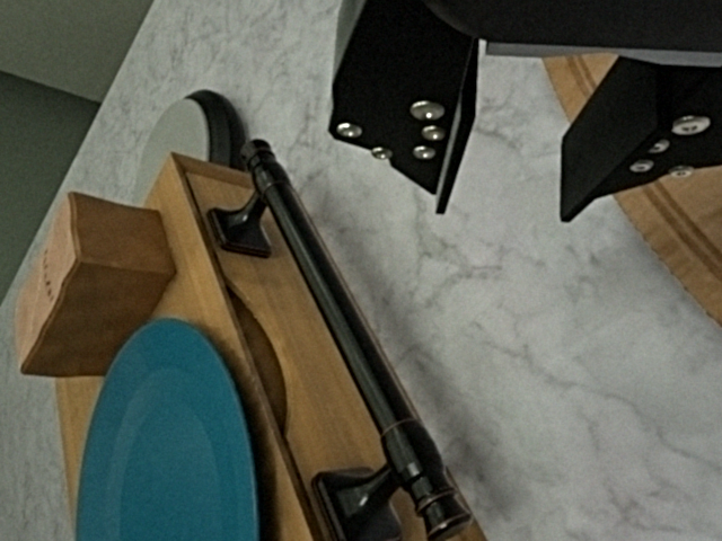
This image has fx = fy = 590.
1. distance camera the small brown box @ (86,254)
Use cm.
40 cm.
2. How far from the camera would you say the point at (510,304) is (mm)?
372 mm.
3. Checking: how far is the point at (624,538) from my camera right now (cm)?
30 cm.
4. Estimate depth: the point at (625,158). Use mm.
107 mm.
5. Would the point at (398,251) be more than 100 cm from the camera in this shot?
No.
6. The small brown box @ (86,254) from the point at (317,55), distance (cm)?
30 cm.
